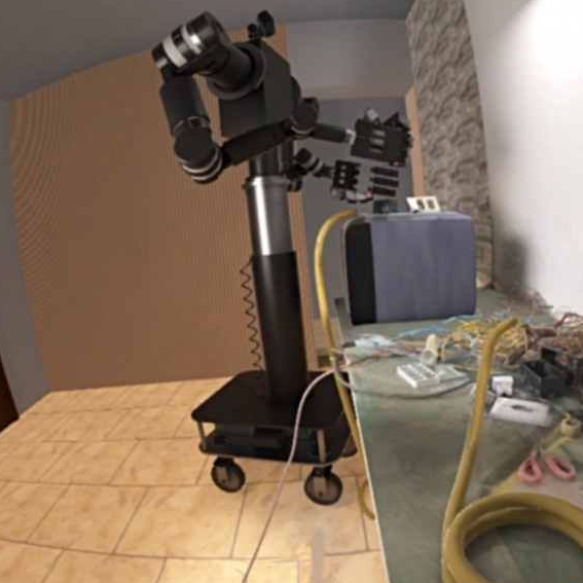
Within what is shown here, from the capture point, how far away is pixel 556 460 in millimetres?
454

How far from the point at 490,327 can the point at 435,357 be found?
328mm

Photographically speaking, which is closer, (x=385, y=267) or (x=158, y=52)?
(x=158, y=52)

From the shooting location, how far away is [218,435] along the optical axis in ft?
5.161

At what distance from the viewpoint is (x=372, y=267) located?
1312mm

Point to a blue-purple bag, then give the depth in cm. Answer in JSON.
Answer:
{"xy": [374, 258], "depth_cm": 130.6}

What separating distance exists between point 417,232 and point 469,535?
1054 mm

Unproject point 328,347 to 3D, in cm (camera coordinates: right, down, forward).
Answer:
(11.2, 16.8, 122.7)

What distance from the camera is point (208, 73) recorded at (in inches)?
44.30

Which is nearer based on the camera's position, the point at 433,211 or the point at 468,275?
the point at 468,275

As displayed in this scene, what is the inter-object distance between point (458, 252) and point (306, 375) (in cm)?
73.2

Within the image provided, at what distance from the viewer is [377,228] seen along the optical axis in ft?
4.237

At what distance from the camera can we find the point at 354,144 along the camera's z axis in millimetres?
1129

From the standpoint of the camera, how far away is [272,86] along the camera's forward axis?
134.1 centimetres

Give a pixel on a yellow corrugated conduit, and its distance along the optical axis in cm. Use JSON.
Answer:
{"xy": [321, 294], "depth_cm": 127.9}

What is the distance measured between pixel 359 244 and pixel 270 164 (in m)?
0.437

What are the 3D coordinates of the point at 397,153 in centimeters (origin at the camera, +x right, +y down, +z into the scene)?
(30.2, -41.6, 114.0)

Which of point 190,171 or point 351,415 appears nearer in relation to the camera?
point 190,171

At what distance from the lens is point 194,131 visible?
0.930 metres
